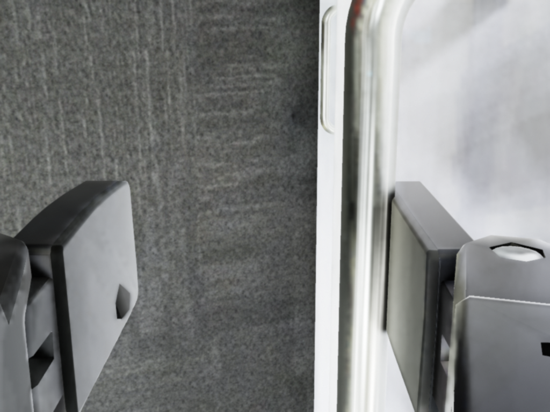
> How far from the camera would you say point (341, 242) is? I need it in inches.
4.0 in
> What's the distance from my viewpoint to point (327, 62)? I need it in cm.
55.3 cm
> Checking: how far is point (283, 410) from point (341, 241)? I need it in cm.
80.5 cm
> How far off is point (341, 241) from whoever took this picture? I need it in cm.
10.1 cm
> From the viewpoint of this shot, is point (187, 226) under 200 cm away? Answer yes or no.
Yes
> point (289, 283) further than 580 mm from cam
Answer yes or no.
Yes
